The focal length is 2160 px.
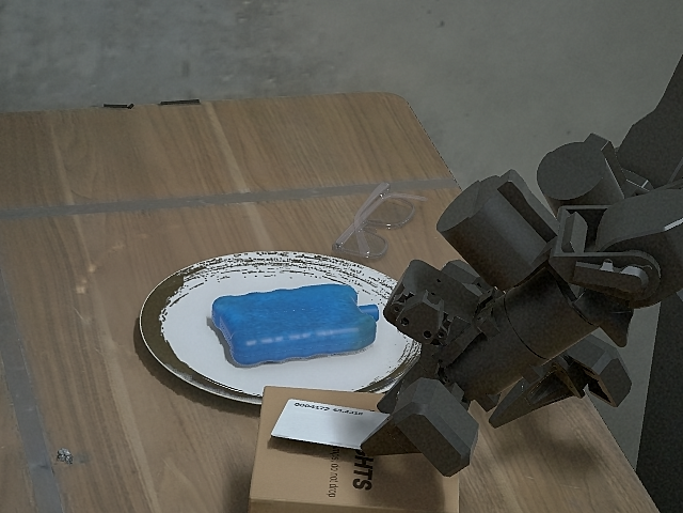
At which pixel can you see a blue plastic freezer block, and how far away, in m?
(251, 314), 1.889 m

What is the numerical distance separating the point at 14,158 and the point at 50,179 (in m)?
0.06

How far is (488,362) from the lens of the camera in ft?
5.01

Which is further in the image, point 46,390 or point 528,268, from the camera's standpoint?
point 46,390

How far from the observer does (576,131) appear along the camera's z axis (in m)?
2.47

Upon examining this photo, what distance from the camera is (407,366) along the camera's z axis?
1866 mm

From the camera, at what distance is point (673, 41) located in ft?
8.02

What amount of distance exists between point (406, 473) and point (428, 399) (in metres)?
0.12

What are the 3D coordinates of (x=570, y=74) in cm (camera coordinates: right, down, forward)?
(25.8, -20.5, 243.3)

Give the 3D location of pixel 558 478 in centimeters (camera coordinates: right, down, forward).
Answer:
(17.6, 17.9, 175.0)

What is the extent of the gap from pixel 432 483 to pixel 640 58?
986 mm

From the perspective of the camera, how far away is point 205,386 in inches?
71.47

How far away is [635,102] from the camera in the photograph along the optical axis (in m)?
2.47

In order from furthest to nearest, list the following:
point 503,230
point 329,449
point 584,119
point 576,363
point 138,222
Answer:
point 584,119 → point 138,222 → point 576,363 → point 329,449 → point 503,230

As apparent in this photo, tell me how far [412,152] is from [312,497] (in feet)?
2.48

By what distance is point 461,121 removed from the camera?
7.973 ft

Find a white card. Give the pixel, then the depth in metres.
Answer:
(334, 433), 1.607 metres

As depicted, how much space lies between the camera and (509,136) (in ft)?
8.05

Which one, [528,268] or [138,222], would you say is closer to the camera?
[528,268]
